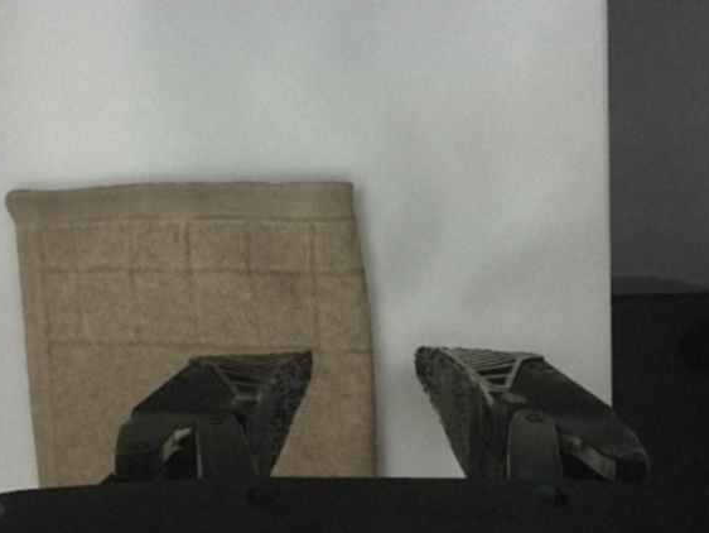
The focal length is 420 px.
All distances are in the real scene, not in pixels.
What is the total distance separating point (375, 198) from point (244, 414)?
118 mm

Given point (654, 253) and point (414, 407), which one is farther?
point (654, 253)

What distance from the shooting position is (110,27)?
0.625ft

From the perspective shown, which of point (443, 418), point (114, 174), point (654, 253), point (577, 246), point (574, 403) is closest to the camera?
point (574, 403)

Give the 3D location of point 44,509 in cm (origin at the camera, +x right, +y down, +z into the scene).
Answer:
(-2.5, 1.9, 3.3)

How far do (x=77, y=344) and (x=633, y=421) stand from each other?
704mm

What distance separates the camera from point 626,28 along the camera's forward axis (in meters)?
0.862

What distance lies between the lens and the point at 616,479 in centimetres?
6.9

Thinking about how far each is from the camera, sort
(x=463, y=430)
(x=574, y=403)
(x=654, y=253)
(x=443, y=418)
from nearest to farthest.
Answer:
(x=574, y=403)
(x=463, y=430)
(x=443, y=418)
(x=654, y=253)

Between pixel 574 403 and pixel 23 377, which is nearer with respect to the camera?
pixel 574 403

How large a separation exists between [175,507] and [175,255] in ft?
0.564

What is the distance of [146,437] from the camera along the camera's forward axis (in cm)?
7.4

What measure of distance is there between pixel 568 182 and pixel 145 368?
20.6cm

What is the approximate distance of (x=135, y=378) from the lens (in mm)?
199

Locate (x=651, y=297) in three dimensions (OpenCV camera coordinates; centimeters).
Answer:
(42.6, 4.4, 60.5)

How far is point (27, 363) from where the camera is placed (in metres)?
0.206

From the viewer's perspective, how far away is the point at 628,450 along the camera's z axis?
0.071 metres

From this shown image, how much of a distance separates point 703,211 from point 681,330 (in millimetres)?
434

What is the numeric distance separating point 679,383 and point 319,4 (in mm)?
698

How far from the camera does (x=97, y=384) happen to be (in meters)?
0.201

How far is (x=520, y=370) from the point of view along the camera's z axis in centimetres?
11.4

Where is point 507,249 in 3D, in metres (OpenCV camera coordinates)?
(0.065, -0.007, 0.178)

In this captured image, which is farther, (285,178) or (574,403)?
(285,178)
